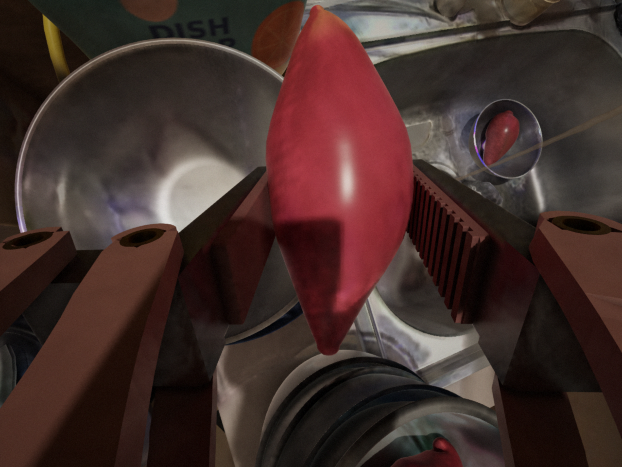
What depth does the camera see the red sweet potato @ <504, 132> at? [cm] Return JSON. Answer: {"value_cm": 48.2}
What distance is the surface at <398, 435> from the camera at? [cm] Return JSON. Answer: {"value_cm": 18.2}
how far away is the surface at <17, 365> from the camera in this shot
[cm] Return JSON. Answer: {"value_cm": 53.4}
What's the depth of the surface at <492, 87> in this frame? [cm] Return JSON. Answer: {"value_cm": 49.4}
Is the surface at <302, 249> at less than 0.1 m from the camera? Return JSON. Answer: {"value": true}
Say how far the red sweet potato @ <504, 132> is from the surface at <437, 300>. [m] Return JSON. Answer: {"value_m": 0.296}
